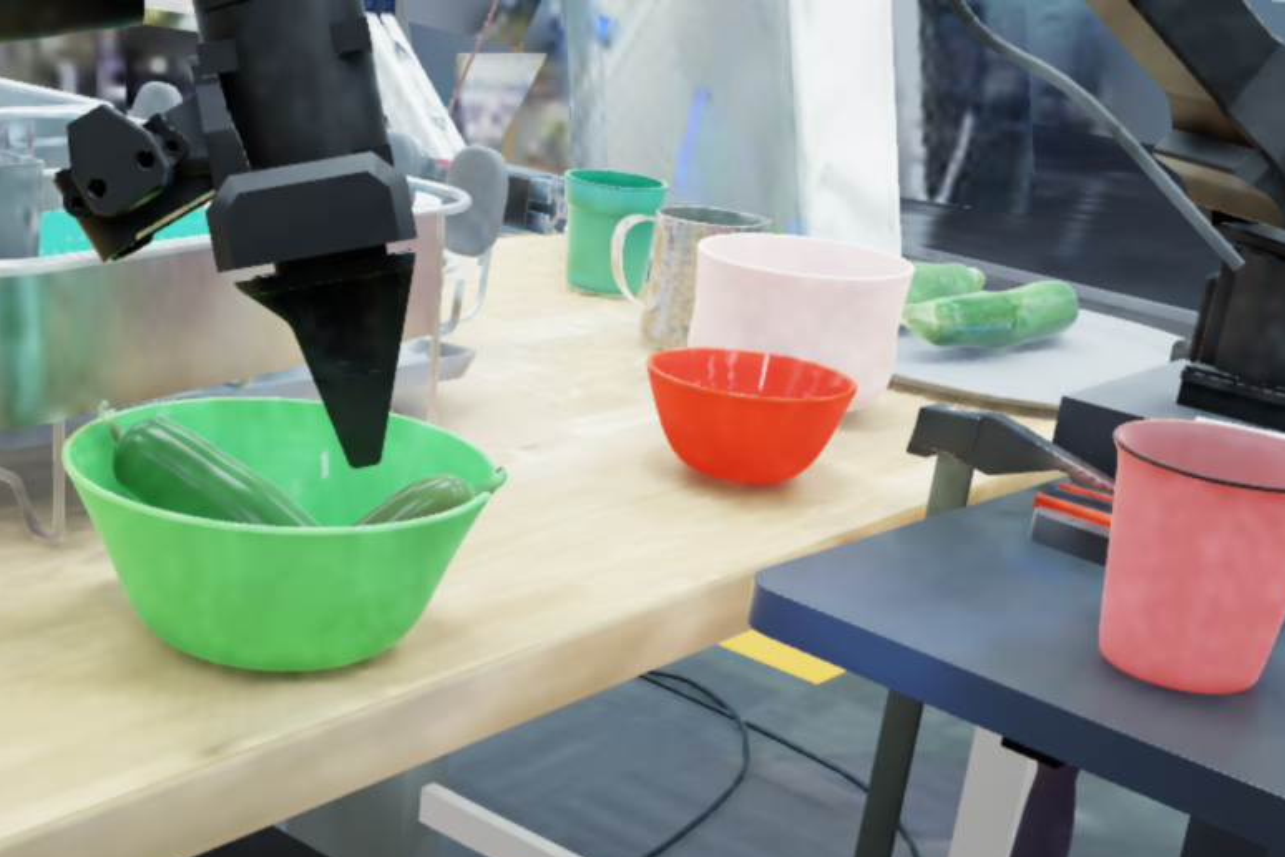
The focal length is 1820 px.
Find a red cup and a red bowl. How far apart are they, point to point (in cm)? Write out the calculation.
Red cup: at (1166, 602), depth ≈ 63.8 cm
Red bowl: at (754, 439), depth ≈ 90.4 cm
Offset in the image plane ≈ 14.6 cm
Depth offset = 90.4 - 63.8 = 26.6 cm
Distance = sqrt(offset in the image plane^2 + depth offset^2) = sqrt(14.6^2 + 26.6^2) = 30.3 cm
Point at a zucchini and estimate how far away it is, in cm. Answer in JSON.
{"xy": [988, 311], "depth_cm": 125.0}
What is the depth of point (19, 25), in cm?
58.4
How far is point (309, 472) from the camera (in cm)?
74.7
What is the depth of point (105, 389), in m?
0.750
